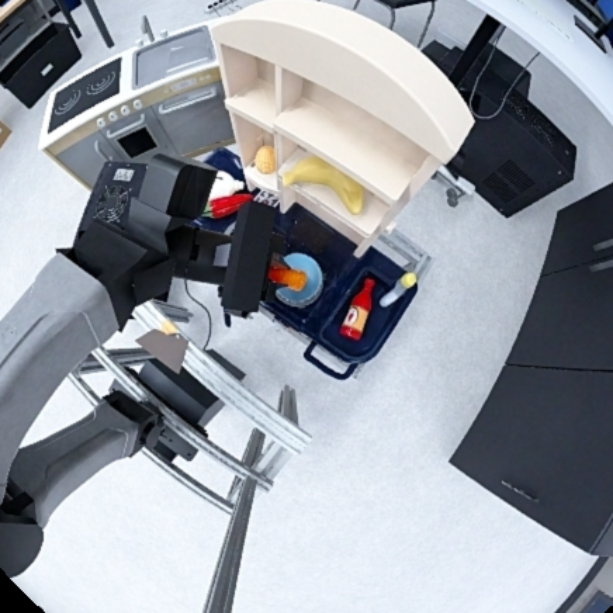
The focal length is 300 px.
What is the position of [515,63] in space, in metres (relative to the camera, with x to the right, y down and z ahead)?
(1.124, -1.309, 0.919)

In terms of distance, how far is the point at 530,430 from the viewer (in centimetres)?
64.2

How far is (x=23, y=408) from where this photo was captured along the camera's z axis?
11.9 cm

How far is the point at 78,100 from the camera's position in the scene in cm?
57.2

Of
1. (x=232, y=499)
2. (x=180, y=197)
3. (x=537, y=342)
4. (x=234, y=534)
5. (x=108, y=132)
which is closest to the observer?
(x=180, y=197)

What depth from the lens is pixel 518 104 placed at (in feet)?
2.150

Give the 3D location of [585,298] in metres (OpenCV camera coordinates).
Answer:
(0.927, -0.006, 0.673)

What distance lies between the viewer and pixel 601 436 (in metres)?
0.399

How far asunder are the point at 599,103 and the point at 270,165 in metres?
0.775

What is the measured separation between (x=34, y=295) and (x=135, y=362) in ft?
2.279

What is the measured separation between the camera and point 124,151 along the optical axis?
0.794 m

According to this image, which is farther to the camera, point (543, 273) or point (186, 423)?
point (543, 273)

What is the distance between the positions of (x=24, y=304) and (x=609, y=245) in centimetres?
134.5

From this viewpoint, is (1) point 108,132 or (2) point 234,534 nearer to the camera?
(2) point 234,534

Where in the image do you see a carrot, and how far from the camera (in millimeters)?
(288, 279), 407 millimeters

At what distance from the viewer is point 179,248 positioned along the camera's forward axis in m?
0.262

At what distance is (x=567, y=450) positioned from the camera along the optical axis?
1.564 ft

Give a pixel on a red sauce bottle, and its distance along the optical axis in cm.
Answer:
(363, 305), 45.6 cm

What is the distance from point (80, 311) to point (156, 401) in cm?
34.9
